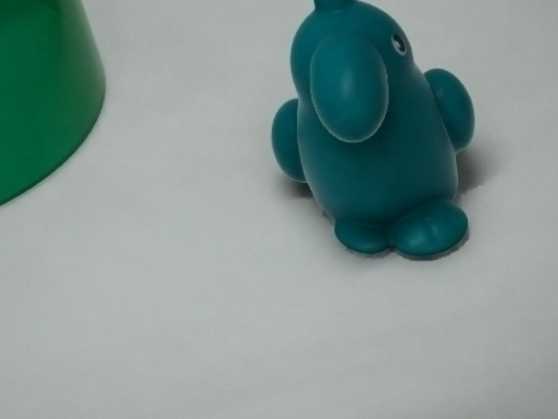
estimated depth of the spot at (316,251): 86 centimetres
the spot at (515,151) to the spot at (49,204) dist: 13 centimetres
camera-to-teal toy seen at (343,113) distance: 82 centimetres
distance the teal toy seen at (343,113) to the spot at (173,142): 10 centimetres
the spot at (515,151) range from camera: 90 centimetres
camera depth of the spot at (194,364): 82 centimetres
